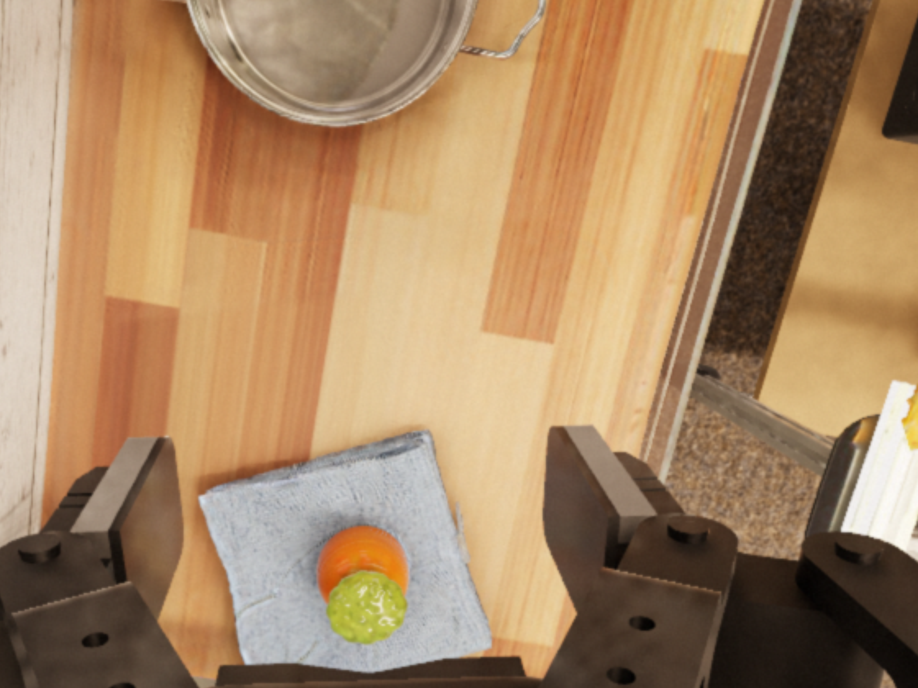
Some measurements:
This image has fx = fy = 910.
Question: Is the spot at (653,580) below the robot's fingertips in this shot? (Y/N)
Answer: Y.

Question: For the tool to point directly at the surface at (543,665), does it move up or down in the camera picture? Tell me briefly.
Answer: Down, in the camera frame.

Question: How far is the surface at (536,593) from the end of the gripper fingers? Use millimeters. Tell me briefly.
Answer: roughly 257 mm

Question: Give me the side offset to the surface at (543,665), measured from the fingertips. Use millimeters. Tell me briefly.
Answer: I'd say 84 mm to the right.

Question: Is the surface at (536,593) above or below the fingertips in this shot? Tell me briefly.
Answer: In the shot, the surface at (536,593) is below the fingertips.

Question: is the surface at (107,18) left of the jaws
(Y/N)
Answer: Y

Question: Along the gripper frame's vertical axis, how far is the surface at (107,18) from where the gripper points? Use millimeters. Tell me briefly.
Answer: 82 mm up relative to the gripper axis.

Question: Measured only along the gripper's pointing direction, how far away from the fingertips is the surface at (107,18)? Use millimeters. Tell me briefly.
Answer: About 223 mm.

